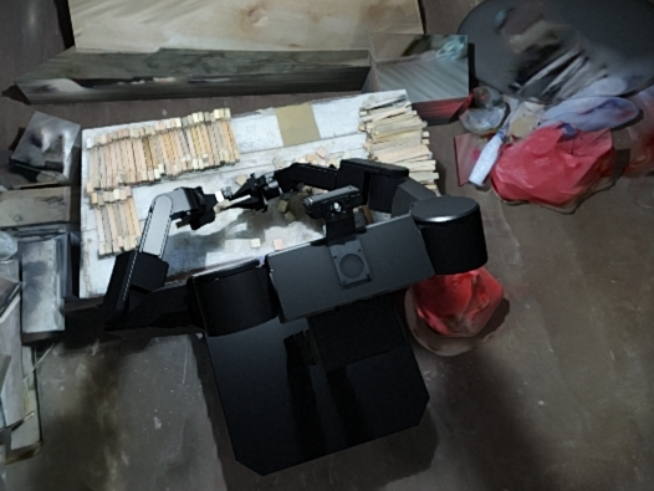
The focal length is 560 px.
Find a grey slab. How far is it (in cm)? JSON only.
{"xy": [36, 265], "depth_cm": 183.7}
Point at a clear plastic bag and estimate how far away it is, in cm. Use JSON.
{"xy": [475, 118], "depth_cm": 214.2}
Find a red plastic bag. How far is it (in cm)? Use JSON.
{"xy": [553, 157], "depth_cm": 197.7}
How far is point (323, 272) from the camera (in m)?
0.926
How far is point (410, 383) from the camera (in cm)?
169.9
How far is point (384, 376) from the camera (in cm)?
170.5
